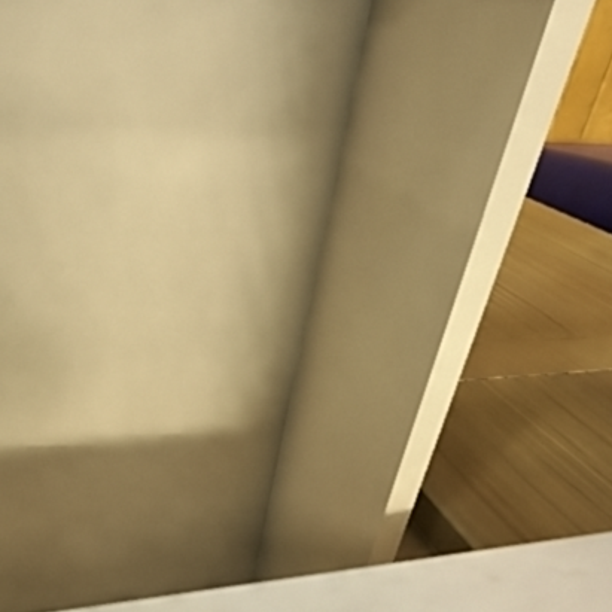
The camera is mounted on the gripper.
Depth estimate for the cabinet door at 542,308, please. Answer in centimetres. Roughly 57.8 cm
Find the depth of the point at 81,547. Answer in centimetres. Roughly 33.5 cm
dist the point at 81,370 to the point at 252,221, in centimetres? Roughly 9.7 cm
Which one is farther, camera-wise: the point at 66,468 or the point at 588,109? The point at 588,109
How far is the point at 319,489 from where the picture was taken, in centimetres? Roughly 32.3 cm
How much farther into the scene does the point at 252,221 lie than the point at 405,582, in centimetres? Roughly 7.6 cm
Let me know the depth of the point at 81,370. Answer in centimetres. Roughly 29.6 cm
